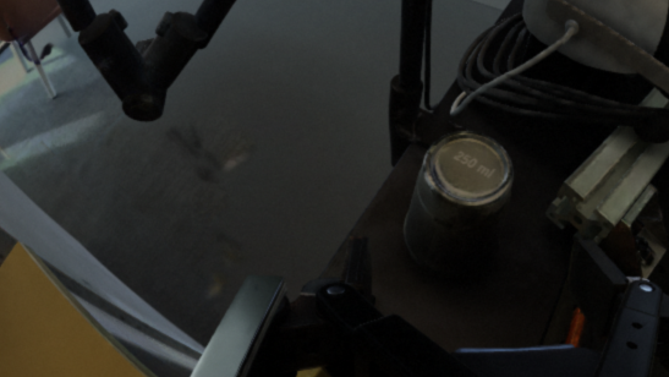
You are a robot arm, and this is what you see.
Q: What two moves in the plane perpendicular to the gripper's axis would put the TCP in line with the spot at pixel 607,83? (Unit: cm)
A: To line the gripper up with the spot at pixel 607,83 in its own frame, it should move 16 cm right and 6 cm up.
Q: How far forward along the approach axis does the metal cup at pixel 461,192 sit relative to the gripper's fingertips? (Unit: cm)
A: The fingertips would draw level with the metal cup at pixel 461,192 after a forward move of 5 cm.
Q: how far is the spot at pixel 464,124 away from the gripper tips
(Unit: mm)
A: Distance from the claw tips to the spot at pixel 464,124 is estimated at 183 mm.
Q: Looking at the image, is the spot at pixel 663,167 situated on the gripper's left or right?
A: In this image, the spot at pixel 663,167 sits on the gripper's right.
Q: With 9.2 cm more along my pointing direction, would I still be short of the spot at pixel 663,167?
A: yes
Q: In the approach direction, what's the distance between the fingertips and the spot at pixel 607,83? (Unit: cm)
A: The remaining forward travel before the fingers are even with the spot at pixel 607,83 is 23 cm.
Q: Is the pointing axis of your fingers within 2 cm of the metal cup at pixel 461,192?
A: yes
